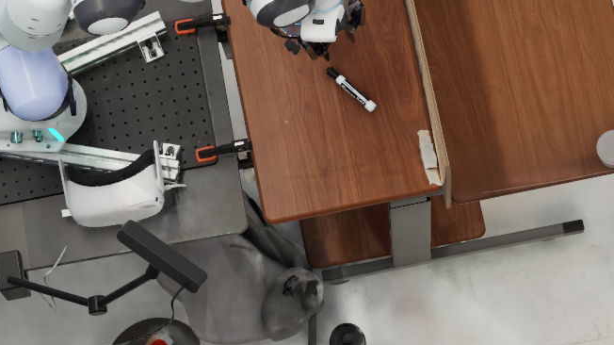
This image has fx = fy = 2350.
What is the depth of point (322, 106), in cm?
457.1
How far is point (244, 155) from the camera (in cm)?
460.2
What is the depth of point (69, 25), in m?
4.678
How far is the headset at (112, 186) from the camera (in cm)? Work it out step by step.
Actual size ≈ 19.0 cm
Opposite edges: (65, 196), (162, 177)
Apparent size = sqrt((162 - 65)^2 + (196 - 177)^2) = 99 px
Distance from the camera = focal length * actual size / apparent size = 2350 * 19.0 / 99 = 451.0 cm
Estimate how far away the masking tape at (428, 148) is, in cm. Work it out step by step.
Actual size ≈ 7.7 cm
Opposite edges: (421, 130), (431, 167)
Apparent size = sqrt((431 - 421)^2 + (167 - 130)^2) = 38 px
Distance from the camera = focal length * actual size / apparent size = 2350 * 7.7 / 38 = 476.2 cm
